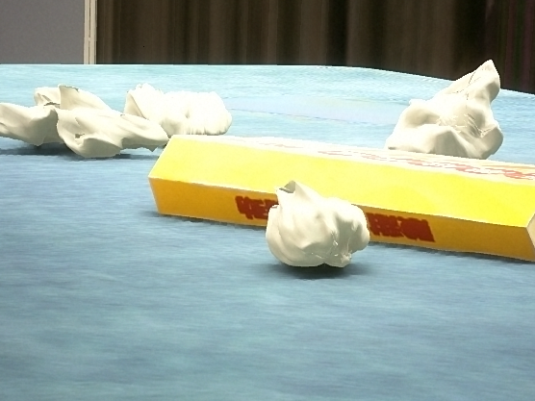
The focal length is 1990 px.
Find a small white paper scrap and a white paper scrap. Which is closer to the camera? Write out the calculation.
Small white paper scrap: pixel (313, 226), depth ≈ 56.4 cm
White paper scrap: pixel (77, 123), depth ≈ 84.6 cm
Depths: 56.4 < 84.6
Answer: small white paper scrap
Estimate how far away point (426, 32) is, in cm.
169.3
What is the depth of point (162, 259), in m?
0.59
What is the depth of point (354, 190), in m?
0.64
